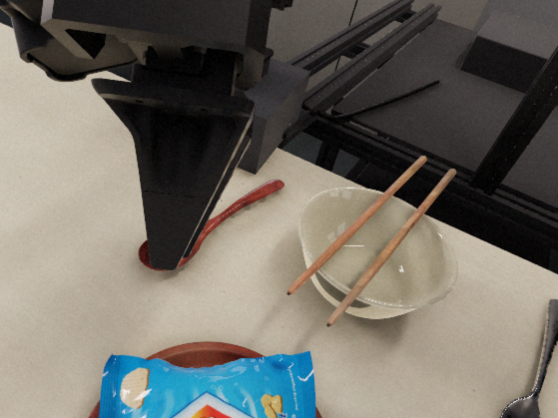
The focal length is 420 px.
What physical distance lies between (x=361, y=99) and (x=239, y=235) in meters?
0.40

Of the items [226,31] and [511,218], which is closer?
[226,31]

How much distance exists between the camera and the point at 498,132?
69.6 centimetres

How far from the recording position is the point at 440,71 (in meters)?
0.85

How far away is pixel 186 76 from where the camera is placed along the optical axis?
14.7 cm

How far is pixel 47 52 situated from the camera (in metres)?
0.18

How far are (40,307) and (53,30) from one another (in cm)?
24.7

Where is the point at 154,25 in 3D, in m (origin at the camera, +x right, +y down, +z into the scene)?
(-0.033, -0.048, 0.108)

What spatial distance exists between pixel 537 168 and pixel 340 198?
407mm

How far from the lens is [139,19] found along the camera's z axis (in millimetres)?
107

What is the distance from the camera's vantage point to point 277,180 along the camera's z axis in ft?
1.48

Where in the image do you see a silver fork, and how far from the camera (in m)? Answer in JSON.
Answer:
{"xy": [516, 412], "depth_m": 0.314}

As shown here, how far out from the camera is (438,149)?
61.9cm

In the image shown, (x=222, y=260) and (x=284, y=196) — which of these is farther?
(x=284, y=196)

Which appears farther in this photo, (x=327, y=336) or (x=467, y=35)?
(x=467, y=35)

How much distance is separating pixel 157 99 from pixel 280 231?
0.27 meters

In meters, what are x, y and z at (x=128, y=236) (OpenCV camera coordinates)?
(-0.133, 0.025, 0.362)

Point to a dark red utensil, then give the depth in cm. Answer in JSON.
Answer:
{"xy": [273, 186], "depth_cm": 43.8}

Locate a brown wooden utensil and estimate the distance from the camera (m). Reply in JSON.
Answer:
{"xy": [289, 291], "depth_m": 0.276}

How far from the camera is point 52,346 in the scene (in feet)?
0.91
